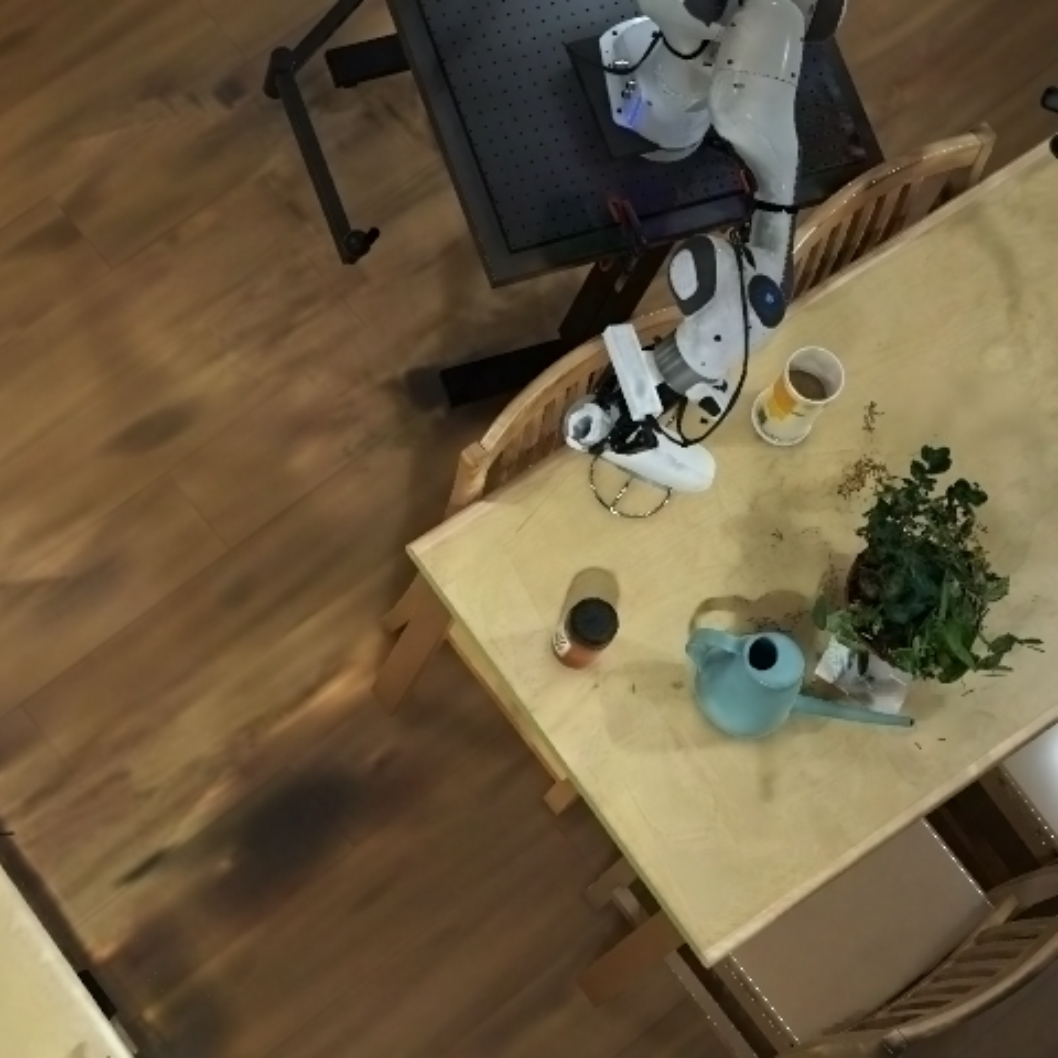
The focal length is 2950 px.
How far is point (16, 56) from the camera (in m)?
5.402
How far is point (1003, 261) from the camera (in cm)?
464.3
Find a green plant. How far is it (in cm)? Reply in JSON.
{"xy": [911, 587], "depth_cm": 432.1}
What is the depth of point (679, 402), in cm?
387.3
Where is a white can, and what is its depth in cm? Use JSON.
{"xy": [787, 422], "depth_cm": 443.1}
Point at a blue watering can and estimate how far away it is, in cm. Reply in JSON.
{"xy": [761, 666], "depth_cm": 438.6}
